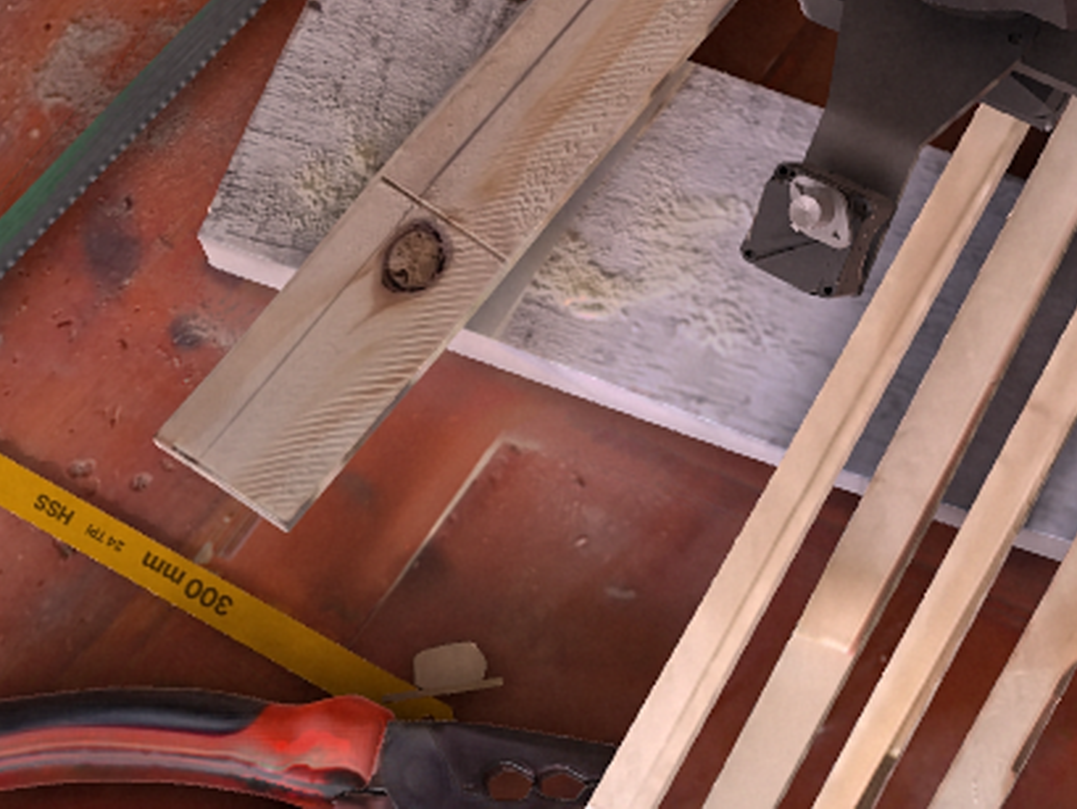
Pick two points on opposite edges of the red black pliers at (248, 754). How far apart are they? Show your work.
Real span ≈ 2.5 cm
Endpoints: (247, 792), (250, 698)
Span in the image = sqrt((250 - 247)^2 + (792 - 698)^2) = 94 px
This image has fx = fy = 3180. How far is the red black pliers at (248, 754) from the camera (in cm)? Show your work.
Depth = focal length * real span / span in the image = 3180 * 2.5 / 94 = 84.6 cm
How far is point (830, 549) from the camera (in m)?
0.870
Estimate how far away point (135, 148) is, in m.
0.925
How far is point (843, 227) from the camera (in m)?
0.727
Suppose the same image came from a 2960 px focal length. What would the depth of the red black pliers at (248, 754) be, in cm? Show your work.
Depth = focal length * real span / span in the image = 2960 * 2.5 / 94 = 78.7 cm
